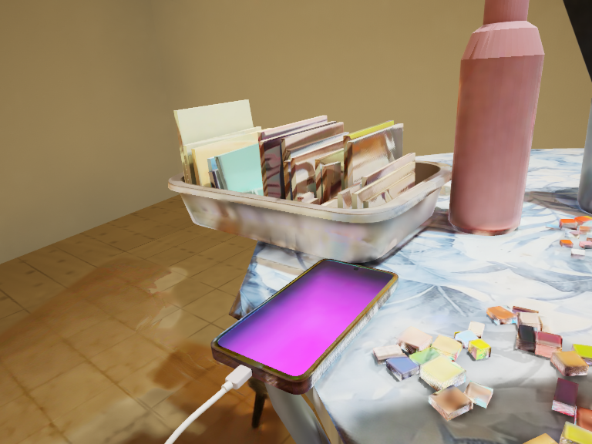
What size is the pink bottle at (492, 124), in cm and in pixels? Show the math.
Physical size ≈ 21.7 cm
Endpoints: (477, 234), (507, 22)
Size in pixels = √((507 − 477)² + (234 − 22)²) = 214 px
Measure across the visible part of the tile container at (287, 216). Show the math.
Physical size ≈ 31.3 cm
Endpoints: (192, 221), (434, 209)
Size in pixels = √((434 − 192)² + (221 − 209)²) = 242 px
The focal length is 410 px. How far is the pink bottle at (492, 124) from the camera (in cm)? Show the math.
Distance = focal length × physical size / size in pixels = 410 × 21.7 / 214 = 41.6 cm
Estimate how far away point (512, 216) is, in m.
0.460
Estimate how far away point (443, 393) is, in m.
0.248
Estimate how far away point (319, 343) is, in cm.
29.2
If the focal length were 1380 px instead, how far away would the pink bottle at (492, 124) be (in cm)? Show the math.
Distance = focal length × physical size / size in pixels = 1380 × 21.7 / 214 = 139.9 cm
